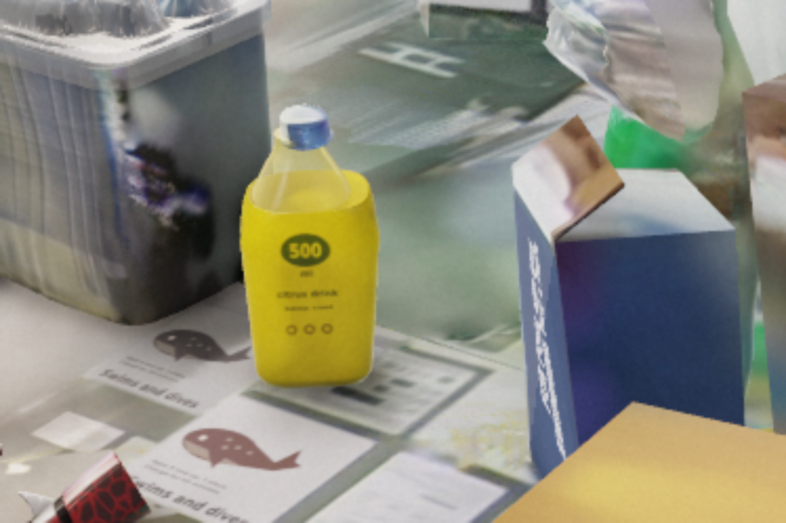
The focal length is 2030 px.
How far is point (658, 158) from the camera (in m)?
1.37
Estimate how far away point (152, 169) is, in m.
1.49
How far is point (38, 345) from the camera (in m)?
1.50
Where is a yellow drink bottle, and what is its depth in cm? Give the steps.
Pixel: (324, 299)
Opposite edges: (309, 149), (309, 386)
Size in pixels = 386 − 149 = 237 px
Actual size ≈ 17.5 cm
Distance = focal length × actual size ÷ size in pixels = 2030 × 17.5 ÷ 237 = 149.9 cm
